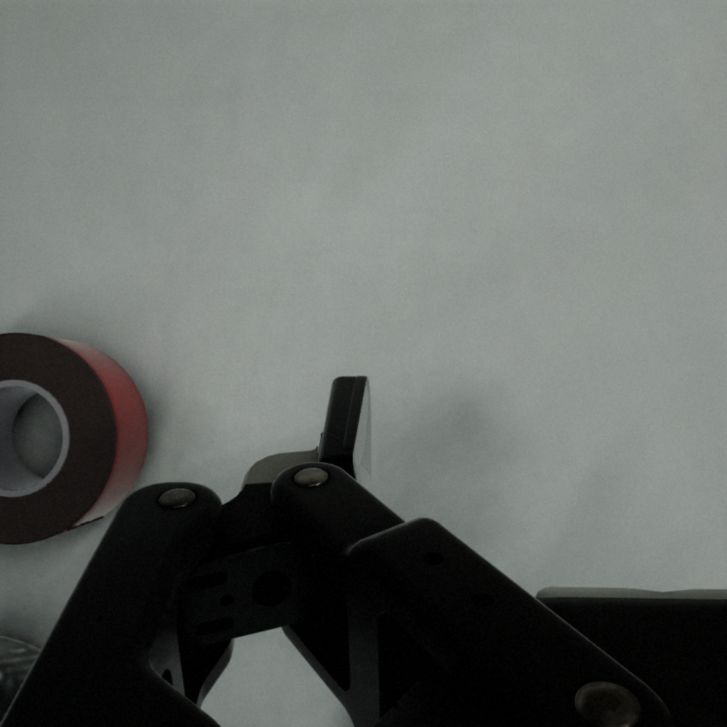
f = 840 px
<question>Distance, the tape roll at column 93, row 434 to pixel column 461, row 247? Answer in a sentence.</question>
<answer>The real-world distance between the tape roll at column 93, row 434 and pixel column 461, row 247 is approximately 4.3 inches.</answer>
<question>Distance, pixel column 415, row 194 to pixel column 352, row 414? Answer in a sentence.</question>
<answer>The real-world distance between pixel column 415, row 194 and pixel column 352, row 414 is approximately 4.2 inches.</answer>
<question>Distance, pixel column 428, row 671 to pixel column 635, row 122? Answer in a sentence.</question>
<answer>The real-world distance between pixel column 428, row 671 and pixel column 635, row 122 is approximately 7.2 inches.</answer>
<question>Distance, pixel column 20, row 312 to pixel column 285, row 263? Answer in a sentence.</question>
<answer>The real-world distance between pixel column 20, row 312 and pixel column 285, row 263 is approximately 3.0 inches.</answer>
<question>How far does the tape roll at column 93, row 434 lie from the point of view of this shot? Answer in a sentence.</question>
<answer>The tape roll at column 93, row 434 sits 8.2 inches from the camera.</answer>
<question>Work out how far pixel column 352, row 414 is from the camera's viewpoint. Answer in a sentence.</question>
<answer>The distance between the lens and pixel column 352, row 414 is 5.7 inches.</answer>
